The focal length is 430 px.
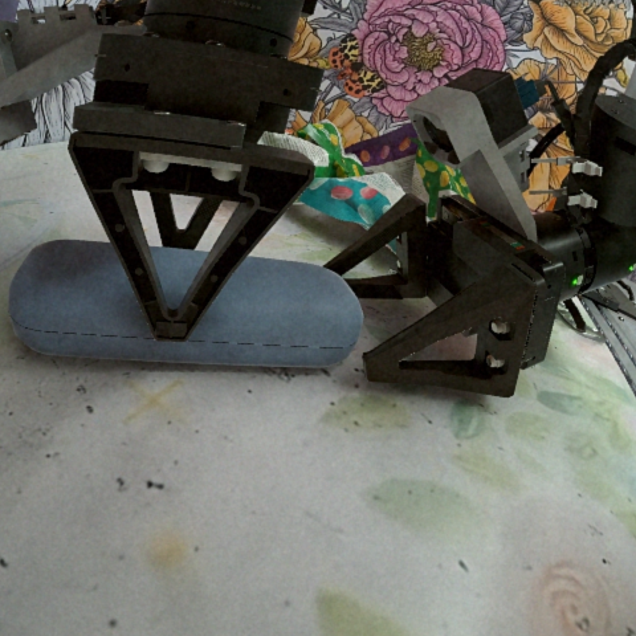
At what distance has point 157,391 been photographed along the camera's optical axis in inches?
6.22

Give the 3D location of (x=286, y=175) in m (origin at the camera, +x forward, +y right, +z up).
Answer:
(0.128, -0.010, 0.044)

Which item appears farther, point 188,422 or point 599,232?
point 599,232

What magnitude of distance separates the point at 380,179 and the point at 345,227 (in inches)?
2.54

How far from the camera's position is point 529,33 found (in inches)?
27.11

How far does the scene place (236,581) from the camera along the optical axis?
10.1cm

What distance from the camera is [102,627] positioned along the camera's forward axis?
0.08 m

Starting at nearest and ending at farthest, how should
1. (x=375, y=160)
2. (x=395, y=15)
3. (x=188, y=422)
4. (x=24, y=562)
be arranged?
(x=24, y=562) → (x=188, y=422) → (x=375, y=160) → (x=395, y=15)

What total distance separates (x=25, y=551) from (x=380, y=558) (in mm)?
106

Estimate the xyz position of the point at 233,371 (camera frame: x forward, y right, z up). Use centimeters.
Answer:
(18.2, -3.7, -2.3)

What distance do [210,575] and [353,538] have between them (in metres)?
0.05

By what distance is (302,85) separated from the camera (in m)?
0.11

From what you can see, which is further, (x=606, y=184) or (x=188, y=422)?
(x=606, y=184)

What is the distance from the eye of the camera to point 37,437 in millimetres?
120

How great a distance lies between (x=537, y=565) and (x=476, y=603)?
0.03 metres

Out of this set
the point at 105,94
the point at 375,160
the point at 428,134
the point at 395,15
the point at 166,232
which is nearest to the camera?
the point at 105,94

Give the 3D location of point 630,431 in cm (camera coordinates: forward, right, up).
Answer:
(22.2, 20.5, -7.4)

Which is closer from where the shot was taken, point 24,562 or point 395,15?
point 24,562

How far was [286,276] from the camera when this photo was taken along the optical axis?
0.633 ft

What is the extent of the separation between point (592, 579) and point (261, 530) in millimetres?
128

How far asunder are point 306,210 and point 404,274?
0.20 m

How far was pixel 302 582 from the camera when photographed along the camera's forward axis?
0.347 ft

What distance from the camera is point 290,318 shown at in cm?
17.5
